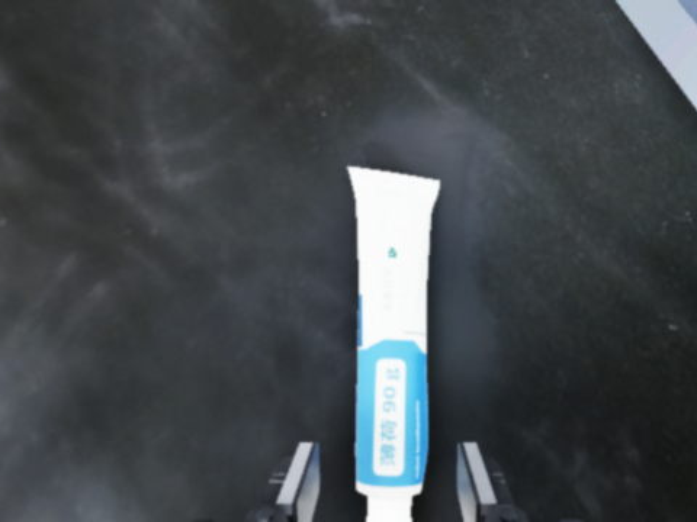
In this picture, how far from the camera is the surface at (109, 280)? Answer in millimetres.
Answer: 283 millimetres
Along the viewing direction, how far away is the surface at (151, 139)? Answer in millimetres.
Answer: 299 millimetres
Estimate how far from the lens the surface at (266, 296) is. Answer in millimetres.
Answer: 271 millimetres
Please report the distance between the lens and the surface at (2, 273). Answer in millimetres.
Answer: 290 millimetres
